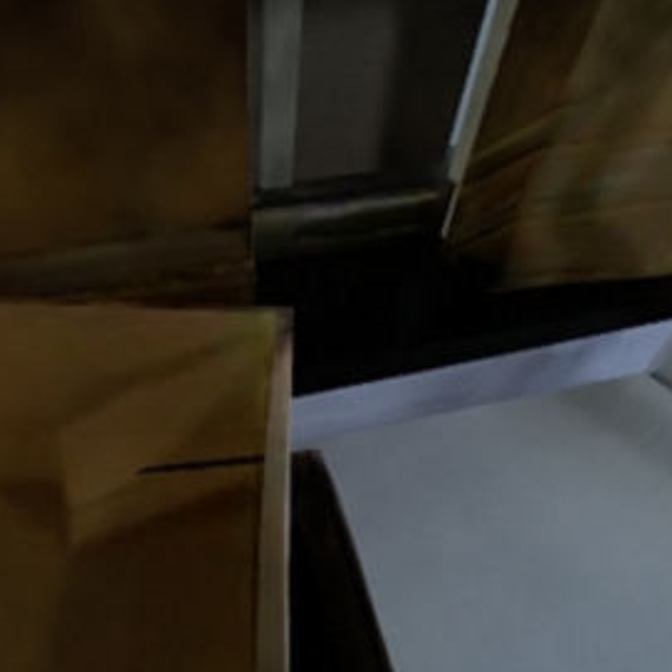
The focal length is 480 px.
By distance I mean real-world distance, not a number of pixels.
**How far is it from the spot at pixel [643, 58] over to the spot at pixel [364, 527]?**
14.1in

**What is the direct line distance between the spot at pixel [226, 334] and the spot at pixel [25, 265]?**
5.2in

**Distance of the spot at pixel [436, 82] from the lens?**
20.8in

